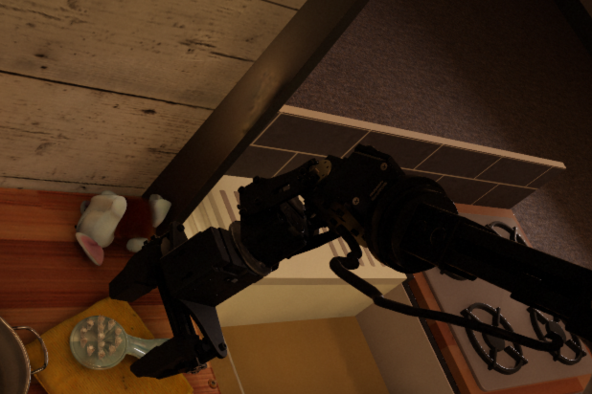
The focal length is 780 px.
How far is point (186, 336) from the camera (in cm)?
49.5
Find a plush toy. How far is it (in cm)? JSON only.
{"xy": [103, 211], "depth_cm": 61.0}
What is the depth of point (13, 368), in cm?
50.7
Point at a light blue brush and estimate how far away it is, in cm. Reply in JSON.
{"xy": [100, 331], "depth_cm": 54.5}
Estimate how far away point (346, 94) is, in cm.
217.6
